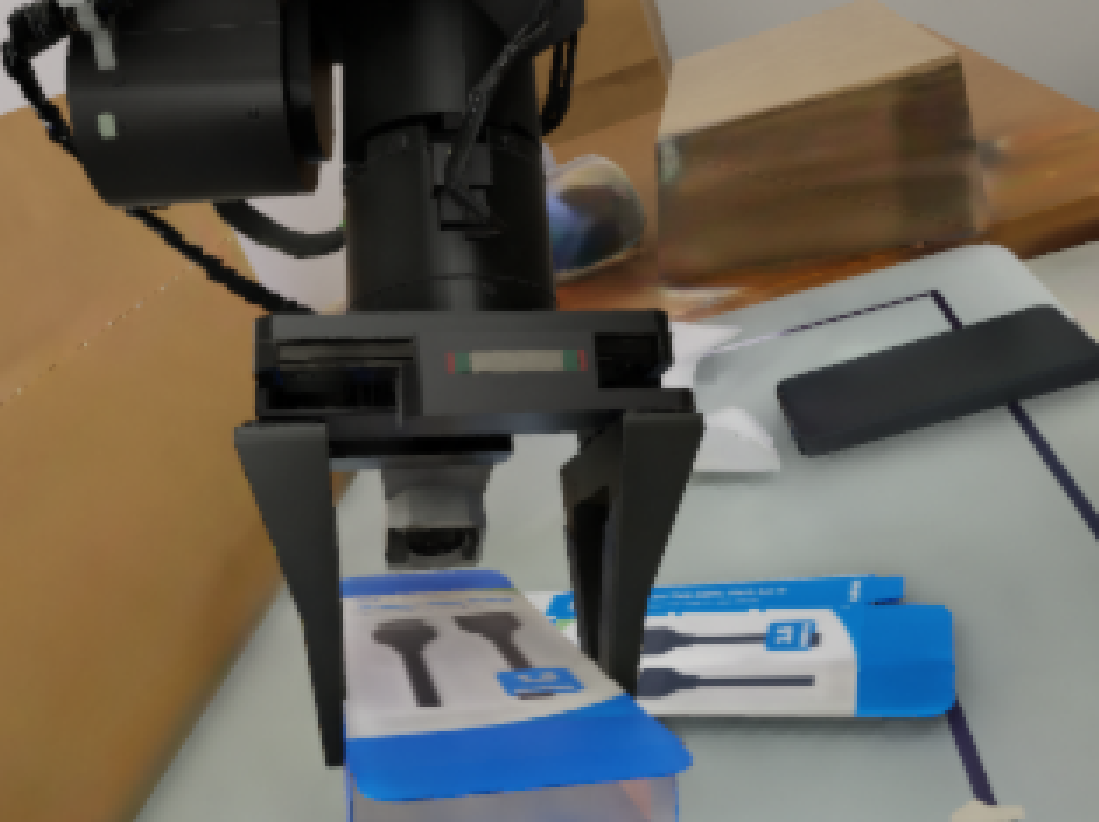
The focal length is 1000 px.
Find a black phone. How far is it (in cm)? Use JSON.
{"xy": [999, 365], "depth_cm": 55.1}
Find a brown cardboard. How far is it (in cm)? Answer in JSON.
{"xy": [789, 78], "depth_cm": 81.1}
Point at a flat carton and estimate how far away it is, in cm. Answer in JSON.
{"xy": [901, 652], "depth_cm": 40.3}
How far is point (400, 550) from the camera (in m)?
0.35
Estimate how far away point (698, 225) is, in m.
0.82
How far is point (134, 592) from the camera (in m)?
0.53
